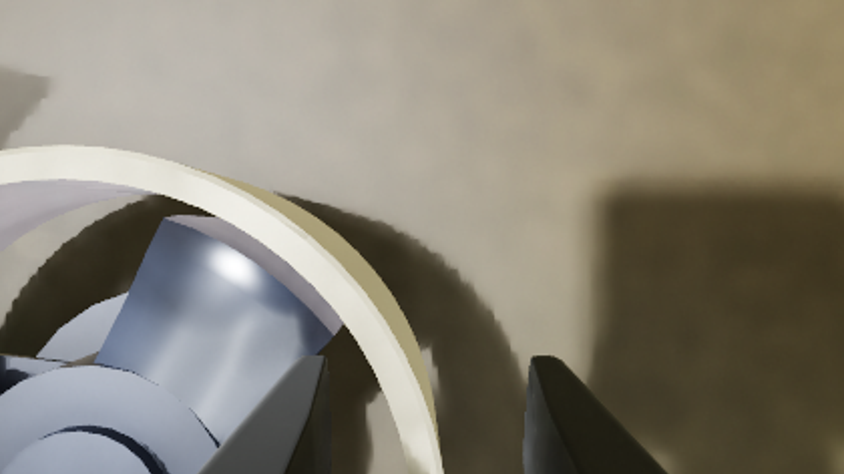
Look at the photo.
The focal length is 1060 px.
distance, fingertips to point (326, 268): 0.018 m
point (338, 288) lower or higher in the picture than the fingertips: higher
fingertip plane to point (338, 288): 0.006 m
